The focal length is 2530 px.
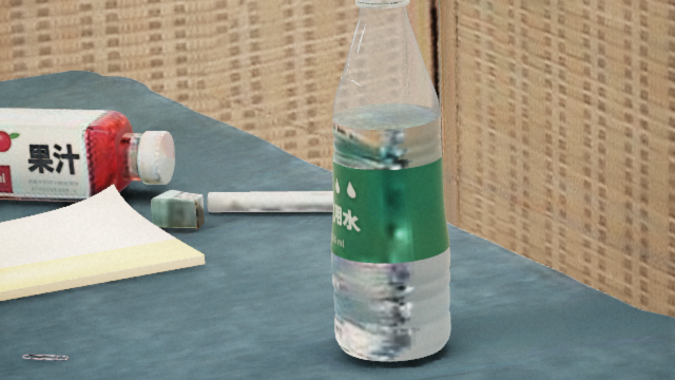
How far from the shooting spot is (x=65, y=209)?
1776 mm

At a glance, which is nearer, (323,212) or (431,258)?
(431,258)

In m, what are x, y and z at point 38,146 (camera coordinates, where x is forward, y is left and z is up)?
(1.816, 0.214, 0.031)

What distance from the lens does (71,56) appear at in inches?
92.52

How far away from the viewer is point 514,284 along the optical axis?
1.603 m

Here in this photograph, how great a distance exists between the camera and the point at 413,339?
145.8 centimetres

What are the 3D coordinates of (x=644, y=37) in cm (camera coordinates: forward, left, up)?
(213.1, -25.9, 12.8)

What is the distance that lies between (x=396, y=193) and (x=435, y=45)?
1008 millimetres

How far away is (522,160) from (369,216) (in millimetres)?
911

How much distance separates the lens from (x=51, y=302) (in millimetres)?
1607

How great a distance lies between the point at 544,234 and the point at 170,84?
14.91 inches

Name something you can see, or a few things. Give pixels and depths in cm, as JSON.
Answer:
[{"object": "light green eraser", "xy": [176, 202], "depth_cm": 174.8}, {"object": "white marker", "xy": [238, 202], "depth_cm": 177.9}, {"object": "clear water bottle", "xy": [369, 177], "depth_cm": 143.3}]

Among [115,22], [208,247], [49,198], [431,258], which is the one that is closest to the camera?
[431,258]

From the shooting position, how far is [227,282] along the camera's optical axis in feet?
5.355

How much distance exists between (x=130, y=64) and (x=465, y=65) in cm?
31.7

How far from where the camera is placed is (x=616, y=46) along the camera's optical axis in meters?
2.171

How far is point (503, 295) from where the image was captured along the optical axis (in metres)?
1.583
